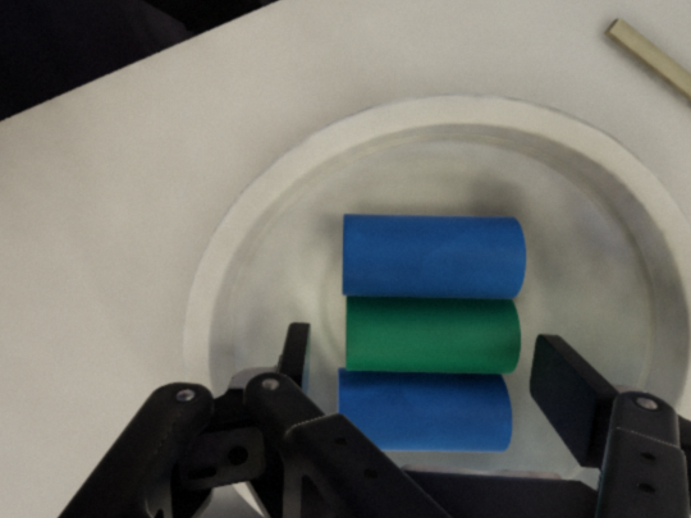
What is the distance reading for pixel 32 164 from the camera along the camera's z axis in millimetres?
186

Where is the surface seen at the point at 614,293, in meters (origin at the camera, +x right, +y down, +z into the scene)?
(0.090, 0.011, 0.165)

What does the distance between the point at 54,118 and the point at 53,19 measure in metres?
0.880

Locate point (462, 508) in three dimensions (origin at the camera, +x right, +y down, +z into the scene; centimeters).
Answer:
(1.9, 4.1, 8.3)

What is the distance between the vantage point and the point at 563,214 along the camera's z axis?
169 mm

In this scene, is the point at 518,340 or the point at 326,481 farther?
the point at 518,340

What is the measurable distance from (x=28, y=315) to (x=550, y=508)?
21.1 centimetres

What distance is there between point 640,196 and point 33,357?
239 mm

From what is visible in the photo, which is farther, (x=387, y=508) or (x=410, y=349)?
(x=410, y=349)

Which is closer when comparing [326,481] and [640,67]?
[326,481]

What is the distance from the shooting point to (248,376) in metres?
0.125

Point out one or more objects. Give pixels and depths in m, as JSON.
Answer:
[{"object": "blue block", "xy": [438, 256], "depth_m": 0.159}, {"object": "stick", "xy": [632, 42], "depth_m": 0.171}]

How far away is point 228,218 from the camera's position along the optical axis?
13.0 centimetres

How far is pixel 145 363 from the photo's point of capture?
0.211 metres

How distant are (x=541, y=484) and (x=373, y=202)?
114mm

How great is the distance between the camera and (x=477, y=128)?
5.05 inches

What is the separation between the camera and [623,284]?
0.523 ft

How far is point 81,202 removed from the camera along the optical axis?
7.50 inches
